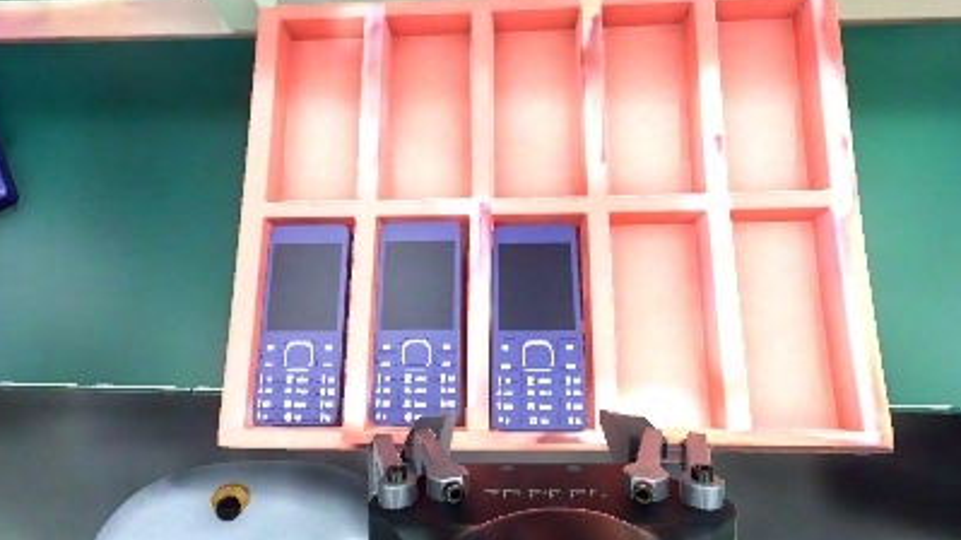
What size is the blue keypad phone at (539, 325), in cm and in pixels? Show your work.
Real span ~ 13.3 cm
Opposite edges: (539, 224), (539, 433)
Span in pixels = 433 - 224 = 209 px
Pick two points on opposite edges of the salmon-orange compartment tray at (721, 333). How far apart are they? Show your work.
Real span ~ 39.3 cm
Opposite edges: (241, 215), (859, 215)
Span in pixels = 859 - 241 = 618 px
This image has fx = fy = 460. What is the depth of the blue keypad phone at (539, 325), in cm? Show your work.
Depth = focal length * real span / span in pixels = 460 * 13.3 / 209 = 29.3 cm
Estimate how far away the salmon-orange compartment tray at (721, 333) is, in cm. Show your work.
Depth = focal length * real span / span in pixels = 460 * 39.3 / 618 = 29.3 cm
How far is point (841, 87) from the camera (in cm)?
29.4
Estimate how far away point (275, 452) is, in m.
1.04
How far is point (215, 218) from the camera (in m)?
0.34
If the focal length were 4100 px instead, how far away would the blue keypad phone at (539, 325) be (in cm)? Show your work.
Depth = focal length * real span / span in pixels = 4100 * 13.3 / 209 = 260.9 cm
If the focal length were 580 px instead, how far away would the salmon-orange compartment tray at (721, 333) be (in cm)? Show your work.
Depth = focal length * real span / span in pixels = 580 * 39.3 / 618 = 36.9 cm
